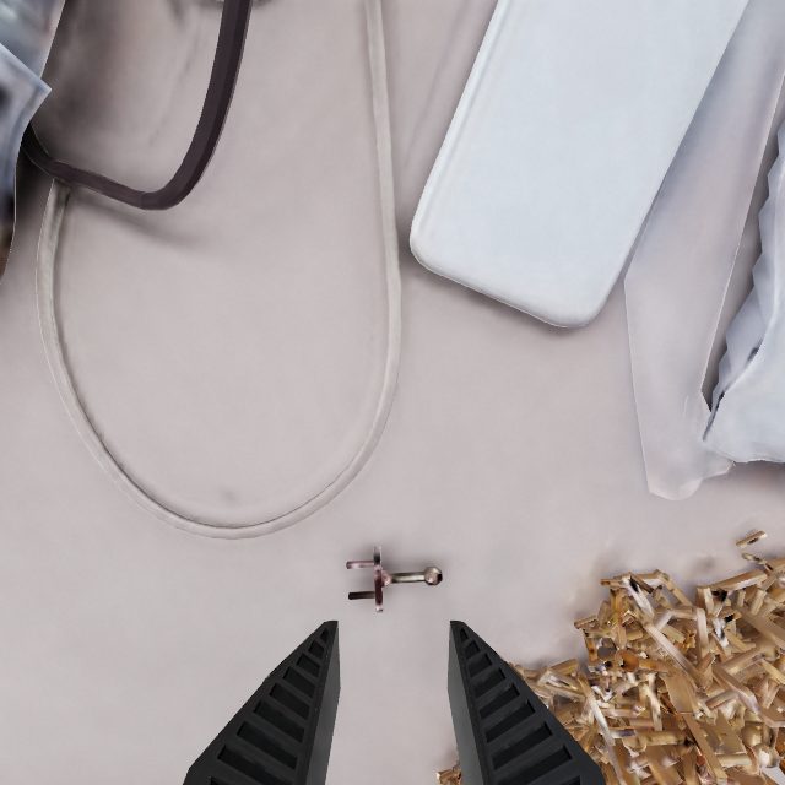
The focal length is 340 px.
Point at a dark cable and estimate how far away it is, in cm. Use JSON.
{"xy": [217, 111], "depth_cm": 9.0}
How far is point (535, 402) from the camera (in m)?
0.13
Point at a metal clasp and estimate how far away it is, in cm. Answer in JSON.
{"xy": [432, 579], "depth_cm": 14.0}
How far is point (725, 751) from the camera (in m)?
0.13
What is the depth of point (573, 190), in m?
0.11
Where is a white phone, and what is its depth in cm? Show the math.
Pixel: (552, 183)
Edge pixels: (467, 81), (667, 170)
Size in the image = sqrt((667 - 467)**2 + (170 - 81)**2) = 219 px
Actual size ~ 7.0 cm
Depth = focal length * actual size / size in the image = 340 * 7.0 / 219 = 10.9 cm
